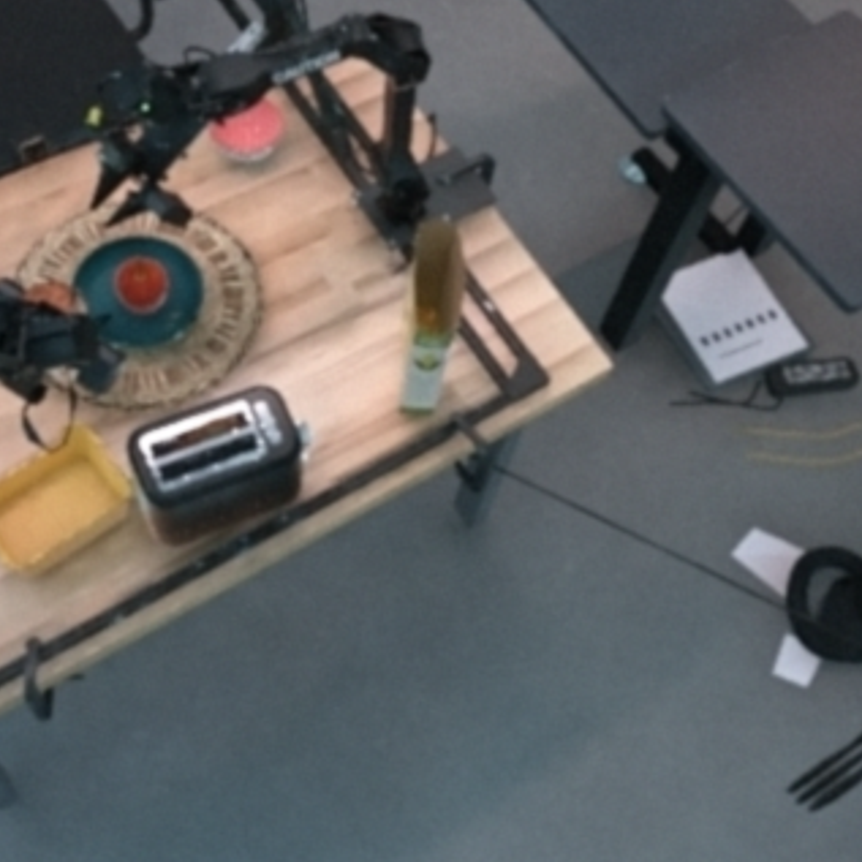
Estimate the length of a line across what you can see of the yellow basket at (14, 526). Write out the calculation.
Physical size ≈ 14.5 cm
Edge pixels: (25, 462), (80, 546)
Apparent size = √((80 - 25)² + (546 - 462)²) = 100 px
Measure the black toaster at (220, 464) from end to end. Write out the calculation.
Physical size ≈ 25.0 cm
Edge pixels: (136, 494), (312, 432)
Apparent size = √((312 - 136)² + (494 - 432)²) = 187 px
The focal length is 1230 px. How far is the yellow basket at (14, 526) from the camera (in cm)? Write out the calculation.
Distance from the camera = focal length · physical size / apparent size = 1230 · 14.5 / 100 = 178.3 cm
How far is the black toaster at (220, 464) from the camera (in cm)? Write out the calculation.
Distance from the camera = focal length · physical size / apparent size = 1230 · 25.0 / 187 = 164.4 cm
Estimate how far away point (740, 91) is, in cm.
227.1
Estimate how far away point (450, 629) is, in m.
2.551
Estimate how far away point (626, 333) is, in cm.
282.6
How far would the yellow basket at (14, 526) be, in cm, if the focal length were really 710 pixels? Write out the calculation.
Distance from the camera = focal length · physical size / apparent size = 710 · 14.5 / 100 = 103.0 cm
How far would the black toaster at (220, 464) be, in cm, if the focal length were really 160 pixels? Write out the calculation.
Distance from the camera = focal length · physical size / apparent size = 160 · 25.0 / 187 = 21.4 cm
